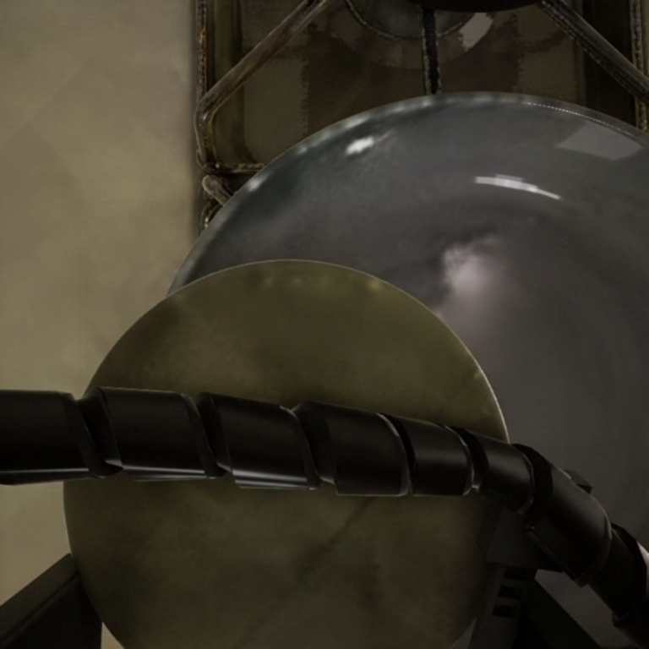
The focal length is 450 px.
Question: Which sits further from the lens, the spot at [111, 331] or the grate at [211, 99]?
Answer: The spot at [111, 331]

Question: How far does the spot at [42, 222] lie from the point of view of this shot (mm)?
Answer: 222 mm

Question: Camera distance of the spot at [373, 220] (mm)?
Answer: 174 mm

